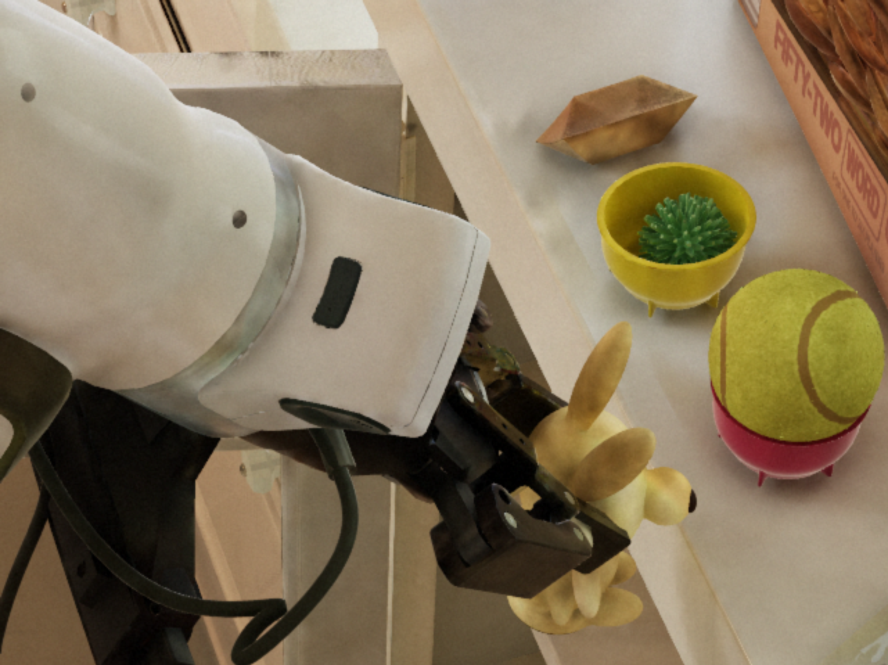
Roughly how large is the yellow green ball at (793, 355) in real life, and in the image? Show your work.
Real span ≈ 6.3 cm
Edges: (708, 355), (883, 355)
Apparent span = 883 - 708 = 175 px
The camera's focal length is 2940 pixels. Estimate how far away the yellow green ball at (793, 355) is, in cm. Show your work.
Distance = focal length * real span / apparent span = 2940 * 6.3 / 175 = 105.8 cm
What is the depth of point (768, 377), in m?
1.04
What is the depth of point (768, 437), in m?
1.06
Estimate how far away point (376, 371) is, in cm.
83.0
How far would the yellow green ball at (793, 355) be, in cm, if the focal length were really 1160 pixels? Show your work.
Distance = focal length * real span / apparent span = 1160 * 6.3 / 175 = 41.8 cm
